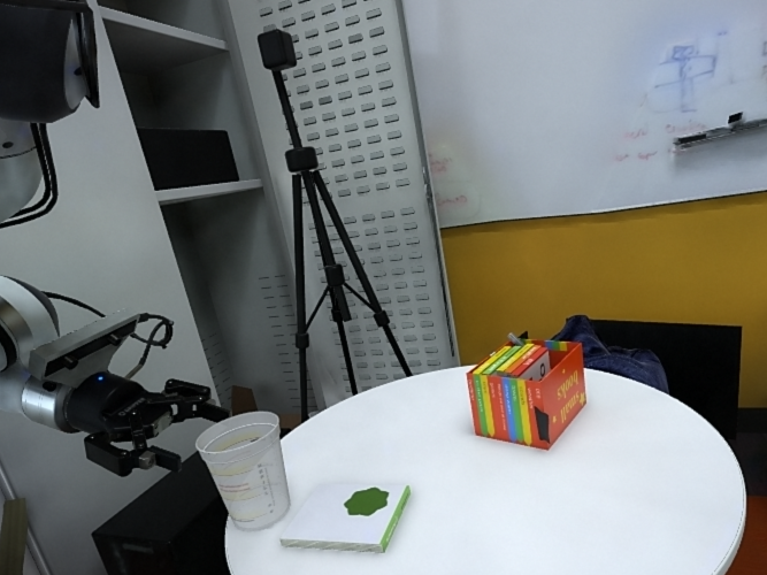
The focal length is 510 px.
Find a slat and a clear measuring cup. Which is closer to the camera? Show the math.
Slat: pixel (15, 512), depth ≈ 97.9 cm
Clear measuring cup: pixel (260, 483), depth ≈ 56.6 cm
Compare the depths: 56.6 < 97.9
Answer: clear measuring cup
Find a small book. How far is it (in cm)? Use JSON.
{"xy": [362, 519], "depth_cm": 55.3}
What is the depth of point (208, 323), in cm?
209.2
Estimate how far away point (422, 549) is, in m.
0.509
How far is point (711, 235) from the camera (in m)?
1.688
